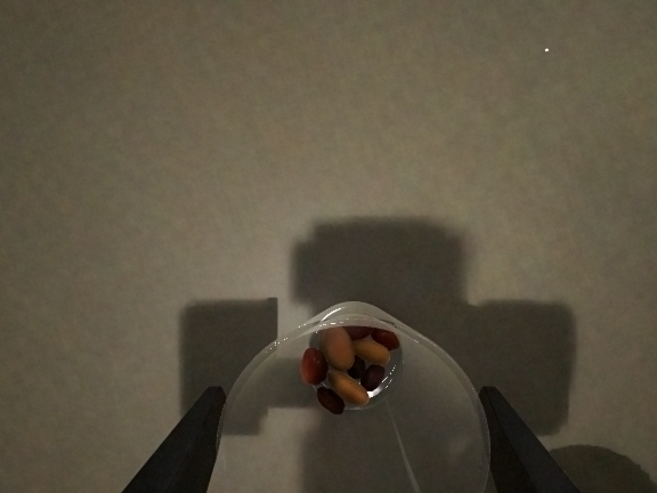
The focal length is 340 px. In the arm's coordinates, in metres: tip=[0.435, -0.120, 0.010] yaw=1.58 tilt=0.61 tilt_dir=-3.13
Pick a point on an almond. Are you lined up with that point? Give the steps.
Almond: pixel (340, 384)
Going straight down, the gripper lands at: (352, 352)
Gap right in the picture ≈ -0.005 m
Gap up in the picture ≈ -0.012 m
Picture right, in the arm's axes = (cos(yaw), sin(yaw)) = (cos(1.58), sin(1.58)) = (-0.009, 1.000)
Picture up, in the arm's axes = (-sin(yaw), cos(yaw)) = (-1.000, -0.009)
Move = gap right × picture right + gap up × picture up = -0.005 × (-0.009, 1.000) + (-0.012) × (-1.000, -0.009) = (0.012, -0.005) m
Goal = tip + move = (0.435, -0.120) + (0.012, -0.005) = (0.447, -0.125) m
Length of the move = √(0.012² + (-0.005)²) = 0.013 m
Lined up (within 0.02 m)? 0.013 < 0.02, so yes
